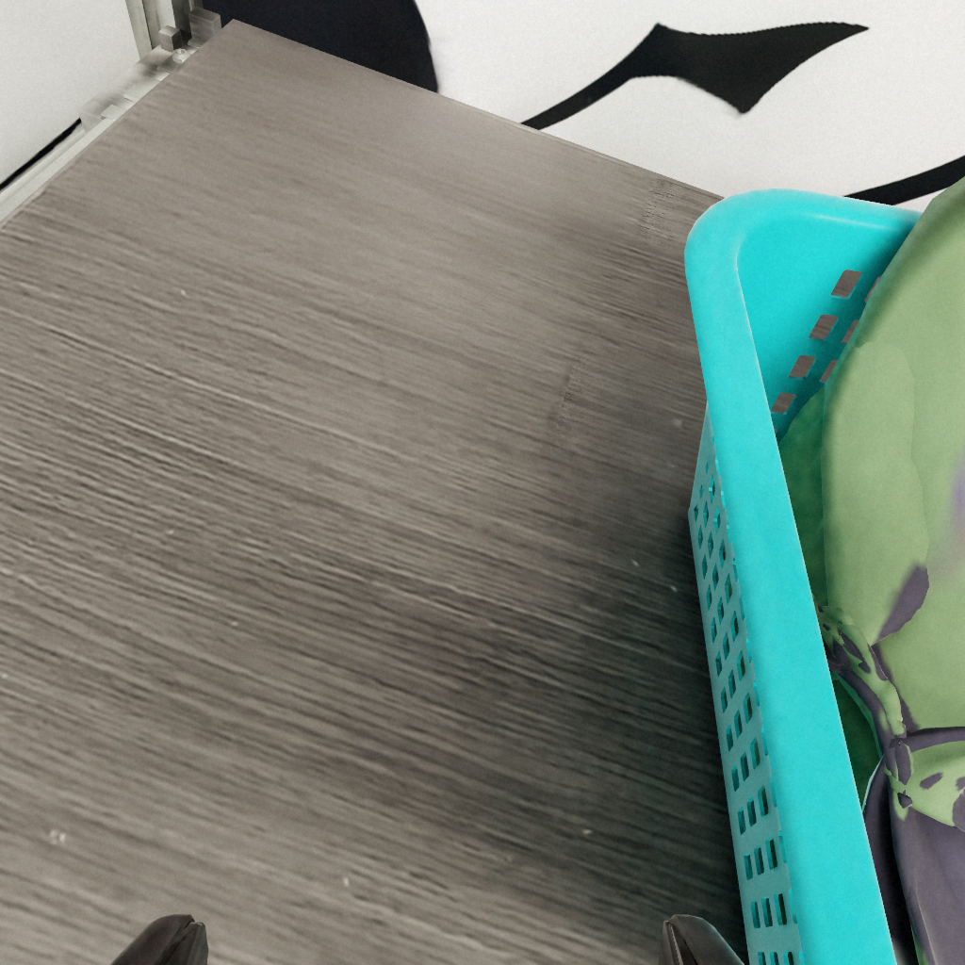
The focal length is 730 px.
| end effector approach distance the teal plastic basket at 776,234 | 14.2 centimetres |
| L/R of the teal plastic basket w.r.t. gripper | right |
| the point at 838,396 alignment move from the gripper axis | 9.9 centimetres to the right / 4.0 centimetres up |
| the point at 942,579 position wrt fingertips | 10.5 centimetres to the right / 1.1 centimetres up / 7.4 centimetres forward |
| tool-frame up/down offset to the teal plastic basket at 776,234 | 7.8 centimetres up |
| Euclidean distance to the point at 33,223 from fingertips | 30.3 centimetres |
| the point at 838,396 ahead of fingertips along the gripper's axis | 11.8 centimetres |
